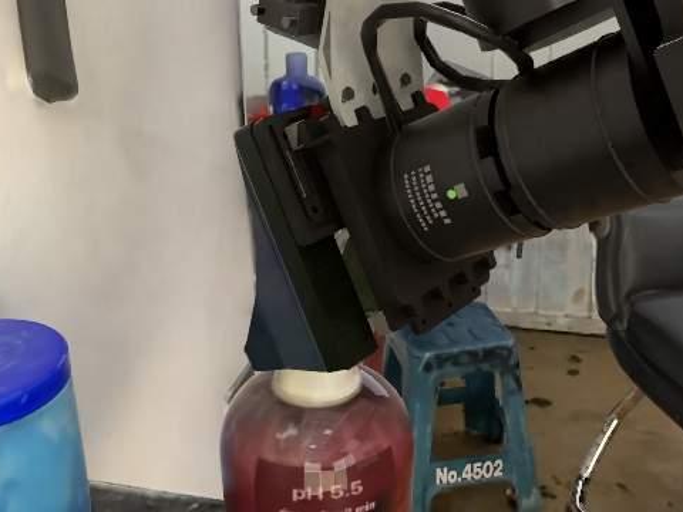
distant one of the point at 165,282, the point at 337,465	point at 165,282
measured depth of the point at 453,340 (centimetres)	199
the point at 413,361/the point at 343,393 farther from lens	point at 413,361
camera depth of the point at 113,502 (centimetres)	56
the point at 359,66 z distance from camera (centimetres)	31
